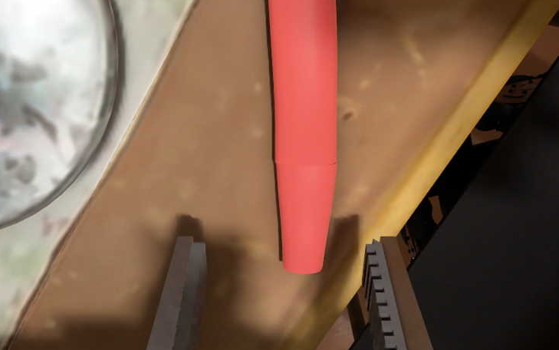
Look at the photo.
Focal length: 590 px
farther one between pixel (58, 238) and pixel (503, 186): pixel (503, 186)
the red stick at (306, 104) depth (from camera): 15 cm
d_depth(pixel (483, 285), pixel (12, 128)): 59 cm
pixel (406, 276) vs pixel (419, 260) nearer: pixel (406, 276)
